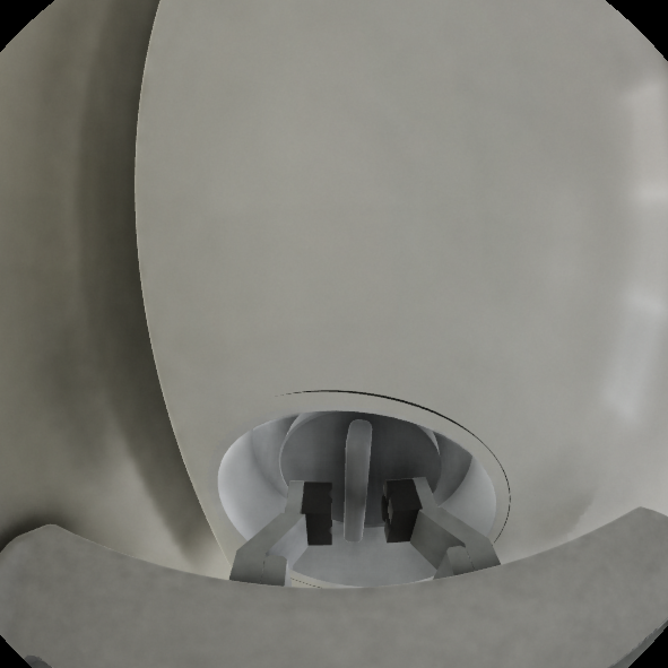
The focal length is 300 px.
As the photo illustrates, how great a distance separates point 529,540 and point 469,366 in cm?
8.2

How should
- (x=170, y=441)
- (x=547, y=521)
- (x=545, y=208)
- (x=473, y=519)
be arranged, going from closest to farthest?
(x=545, y=208)
(x=547, y=521)
(x=473, y=519)
(x=170, y=441)

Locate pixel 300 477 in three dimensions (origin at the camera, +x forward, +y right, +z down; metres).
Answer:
(0.115, -0.014, 0.059)

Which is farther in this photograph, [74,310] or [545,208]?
[74,310]

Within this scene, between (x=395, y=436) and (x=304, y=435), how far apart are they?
3.3 centimetres

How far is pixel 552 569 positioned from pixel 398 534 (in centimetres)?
5.2

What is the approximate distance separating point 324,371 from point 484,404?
1.53 inches

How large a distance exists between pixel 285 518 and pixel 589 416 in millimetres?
91

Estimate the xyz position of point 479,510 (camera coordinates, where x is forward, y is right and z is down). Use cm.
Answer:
(9.1, 5.5, 6.5)

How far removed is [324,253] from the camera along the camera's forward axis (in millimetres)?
61

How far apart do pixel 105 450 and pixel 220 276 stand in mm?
89

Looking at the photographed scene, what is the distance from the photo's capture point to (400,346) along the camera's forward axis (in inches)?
2.52

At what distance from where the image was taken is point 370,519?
0.387 feet

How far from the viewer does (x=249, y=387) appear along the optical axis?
0.075 meters

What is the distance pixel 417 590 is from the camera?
0.046 m

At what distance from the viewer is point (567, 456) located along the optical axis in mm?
64

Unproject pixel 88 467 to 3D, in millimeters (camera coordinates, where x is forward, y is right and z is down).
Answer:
(78, -91, 49)

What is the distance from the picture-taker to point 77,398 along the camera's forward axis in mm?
78

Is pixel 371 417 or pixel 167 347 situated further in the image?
pixel 371 417

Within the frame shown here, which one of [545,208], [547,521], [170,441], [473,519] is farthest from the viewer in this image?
[170,441]

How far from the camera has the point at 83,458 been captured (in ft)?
0.251

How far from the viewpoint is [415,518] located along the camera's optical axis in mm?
81

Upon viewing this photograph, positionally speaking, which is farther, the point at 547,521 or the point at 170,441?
the point at 170,441
